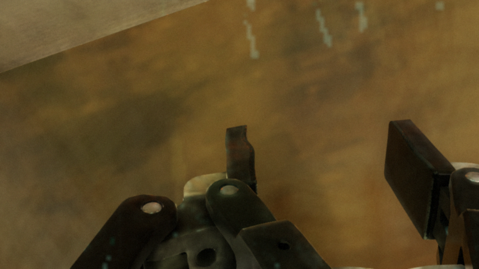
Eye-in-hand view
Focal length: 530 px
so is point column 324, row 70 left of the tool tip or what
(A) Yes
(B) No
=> B
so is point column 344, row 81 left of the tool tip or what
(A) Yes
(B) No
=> B
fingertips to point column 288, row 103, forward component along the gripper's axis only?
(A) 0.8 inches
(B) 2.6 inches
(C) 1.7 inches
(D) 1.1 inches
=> B
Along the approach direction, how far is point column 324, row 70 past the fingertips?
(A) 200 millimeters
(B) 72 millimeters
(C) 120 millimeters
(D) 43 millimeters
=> B
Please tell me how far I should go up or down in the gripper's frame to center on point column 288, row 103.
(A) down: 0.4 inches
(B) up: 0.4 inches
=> A
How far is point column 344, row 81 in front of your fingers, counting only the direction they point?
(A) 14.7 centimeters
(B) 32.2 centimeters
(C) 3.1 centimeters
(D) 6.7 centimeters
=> D
